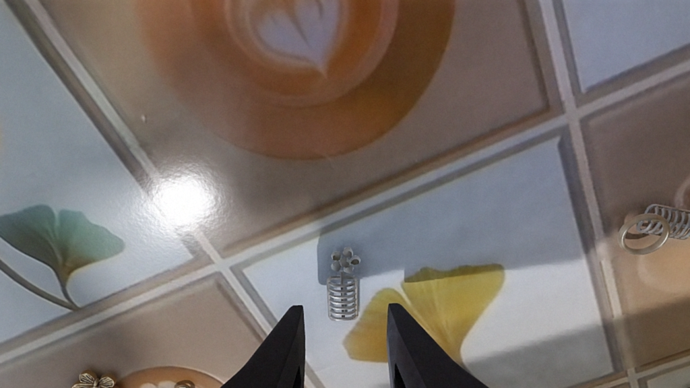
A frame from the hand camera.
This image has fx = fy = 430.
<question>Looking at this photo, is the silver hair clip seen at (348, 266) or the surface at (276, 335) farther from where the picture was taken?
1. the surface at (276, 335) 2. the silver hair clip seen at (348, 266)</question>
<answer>2</answer>
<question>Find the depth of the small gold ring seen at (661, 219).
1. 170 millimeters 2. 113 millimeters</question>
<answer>2</answer>
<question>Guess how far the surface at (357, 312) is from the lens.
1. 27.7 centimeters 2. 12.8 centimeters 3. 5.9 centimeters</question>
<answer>2</answer>
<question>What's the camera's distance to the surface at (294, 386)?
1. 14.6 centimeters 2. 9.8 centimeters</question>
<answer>2</answer>
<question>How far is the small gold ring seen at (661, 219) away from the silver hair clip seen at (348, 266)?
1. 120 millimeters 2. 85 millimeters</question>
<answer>2</answer>
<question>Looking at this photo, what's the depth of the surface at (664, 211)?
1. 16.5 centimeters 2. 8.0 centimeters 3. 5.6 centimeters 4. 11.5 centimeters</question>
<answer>4</answer>
